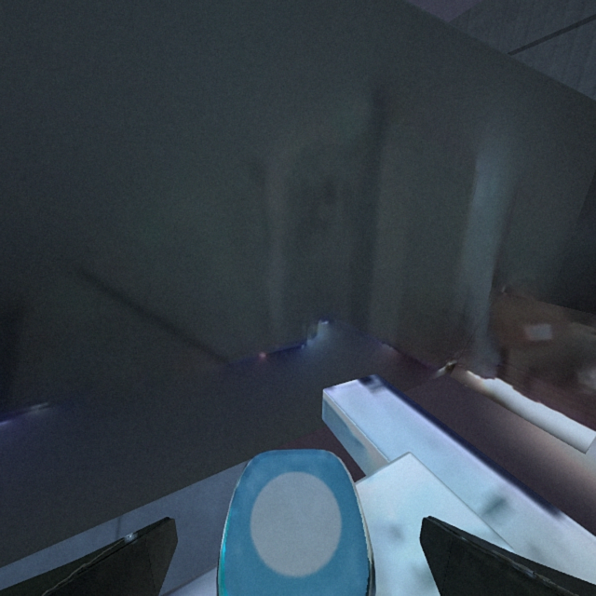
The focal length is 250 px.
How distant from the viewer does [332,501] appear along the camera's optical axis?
0.128 metres

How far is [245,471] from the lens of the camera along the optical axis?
0.145 meters

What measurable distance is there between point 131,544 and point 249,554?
6.6 cm

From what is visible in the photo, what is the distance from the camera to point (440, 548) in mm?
77

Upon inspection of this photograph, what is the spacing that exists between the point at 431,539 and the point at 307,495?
0.215 ft

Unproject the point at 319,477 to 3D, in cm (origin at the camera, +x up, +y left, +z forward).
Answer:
(-9.9, -1.2, 14.0)

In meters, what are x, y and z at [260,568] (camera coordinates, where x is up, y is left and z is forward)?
(-0.111, 0.015, 0.104)

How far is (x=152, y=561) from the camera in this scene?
0.074 meters

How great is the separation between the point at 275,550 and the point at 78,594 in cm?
8.4

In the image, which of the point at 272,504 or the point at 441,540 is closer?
the point at 441,540

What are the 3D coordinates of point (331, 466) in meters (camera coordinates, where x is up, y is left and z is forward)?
(-0.097, -0.019, 0.146)

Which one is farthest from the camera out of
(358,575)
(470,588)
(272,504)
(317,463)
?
(317,463)

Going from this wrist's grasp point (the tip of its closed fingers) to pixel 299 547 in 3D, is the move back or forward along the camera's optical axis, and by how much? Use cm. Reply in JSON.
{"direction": "forward", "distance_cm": 2.3}

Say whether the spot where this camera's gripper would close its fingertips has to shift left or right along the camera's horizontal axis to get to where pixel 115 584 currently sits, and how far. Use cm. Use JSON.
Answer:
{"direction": "left", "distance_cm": 4.3}

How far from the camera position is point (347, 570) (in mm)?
104

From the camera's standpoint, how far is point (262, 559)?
0.107 m

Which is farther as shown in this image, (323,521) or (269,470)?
(269,470)

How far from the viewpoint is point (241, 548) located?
0.110 meters

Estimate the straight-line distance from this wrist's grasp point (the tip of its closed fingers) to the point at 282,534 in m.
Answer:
0.043

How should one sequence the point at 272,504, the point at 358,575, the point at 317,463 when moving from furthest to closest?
the point at 317,463, the point at 272,504, the point at 358,575

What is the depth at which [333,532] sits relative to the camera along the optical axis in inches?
4.56

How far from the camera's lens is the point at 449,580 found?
0.240 ft

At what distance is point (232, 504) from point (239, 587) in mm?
33

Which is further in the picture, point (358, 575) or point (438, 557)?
point (358, 575)

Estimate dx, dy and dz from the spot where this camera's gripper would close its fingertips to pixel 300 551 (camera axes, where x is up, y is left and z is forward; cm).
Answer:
(-3.5, -0.1, 2.1)

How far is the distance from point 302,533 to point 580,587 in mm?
101

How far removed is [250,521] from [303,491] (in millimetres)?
29
